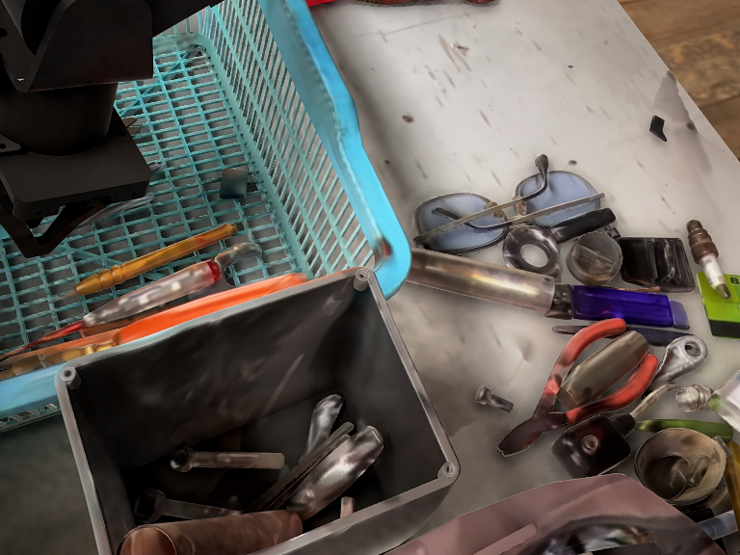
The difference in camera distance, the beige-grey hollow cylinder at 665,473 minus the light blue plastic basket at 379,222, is 0.064m.
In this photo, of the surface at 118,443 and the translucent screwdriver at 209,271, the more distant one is the translucent screwdriver at 209,271.
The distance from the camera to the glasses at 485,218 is 0.553m.
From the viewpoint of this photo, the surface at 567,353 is 0.493m away.
